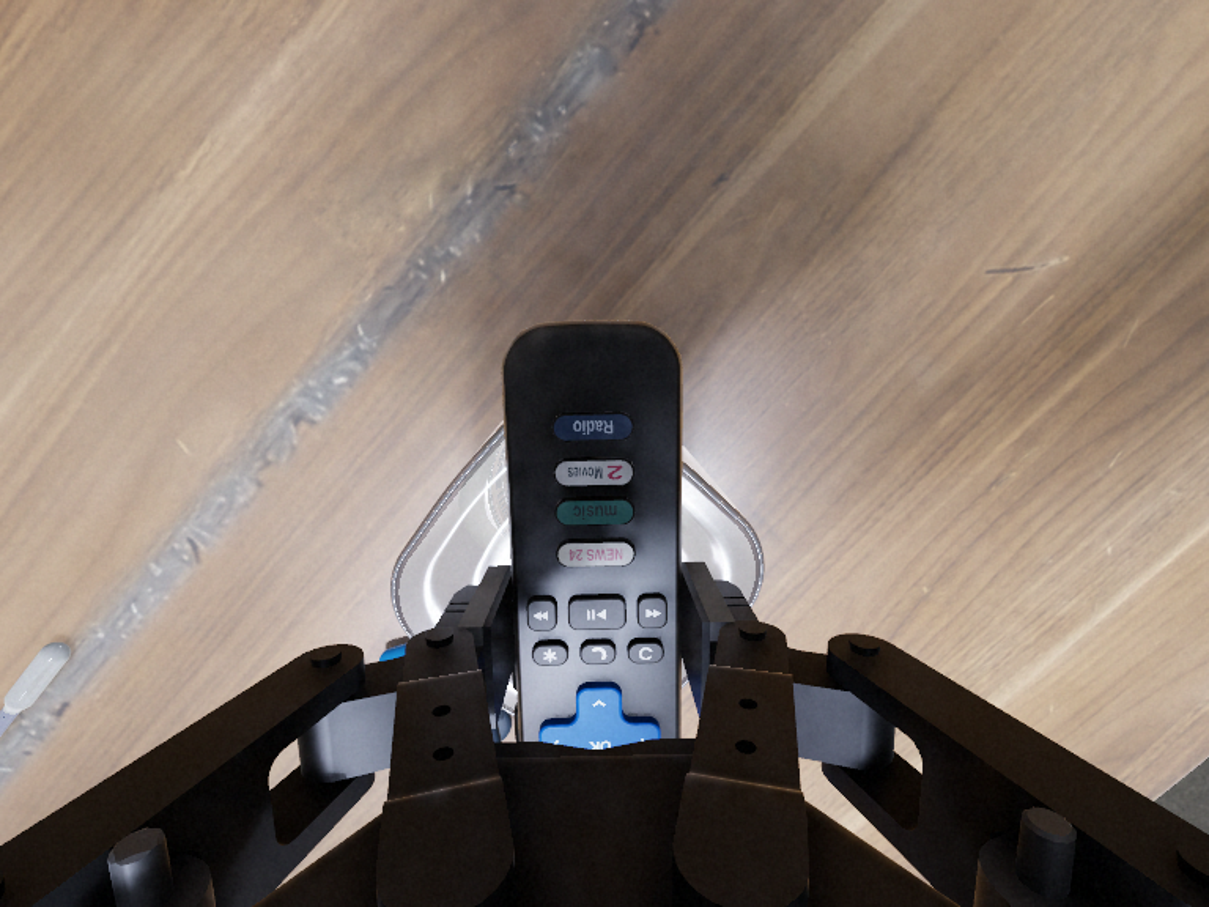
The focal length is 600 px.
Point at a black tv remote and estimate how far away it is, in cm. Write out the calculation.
Location: (595, 531)
Endpoints: (508, 534), (681, 534)
Span in the image = 681 − 508 = 173 px
Real span ≈ 3.9 cm
Distance = focal length × real span ÷ span in the image = 600 × 3.9 ÷ 173 = 13.5 cm
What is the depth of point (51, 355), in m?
0.27
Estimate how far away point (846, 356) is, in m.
0.28
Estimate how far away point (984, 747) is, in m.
0.08
